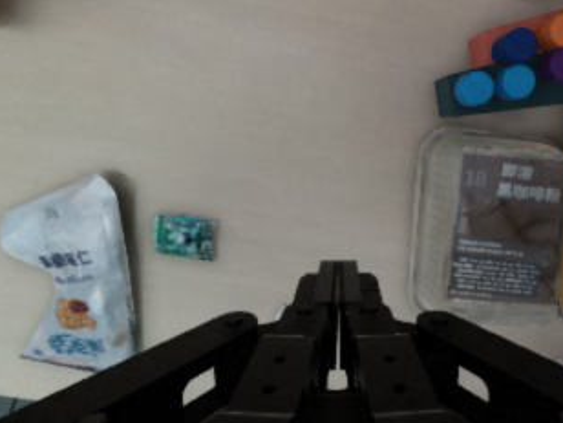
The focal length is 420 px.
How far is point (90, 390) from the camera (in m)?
0.08
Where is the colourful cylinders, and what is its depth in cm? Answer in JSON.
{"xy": [543, 44], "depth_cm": 31.3}
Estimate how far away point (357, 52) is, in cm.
35.7
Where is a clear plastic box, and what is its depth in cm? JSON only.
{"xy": [483, 195], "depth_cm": 32.1}
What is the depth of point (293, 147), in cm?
36.8
